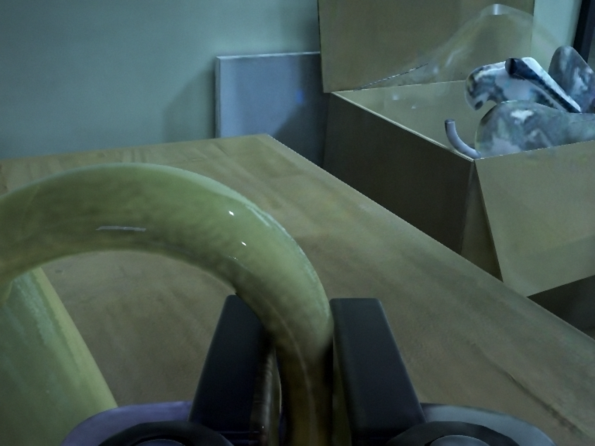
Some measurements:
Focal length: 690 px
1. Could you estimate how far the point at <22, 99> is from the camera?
About 1.55 m.
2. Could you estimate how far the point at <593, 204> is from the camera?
About 1.44 m.
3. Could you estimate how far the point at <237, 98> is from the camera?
About 1.75 m.
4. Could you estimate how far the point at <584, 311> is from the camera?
About 1.67 m.
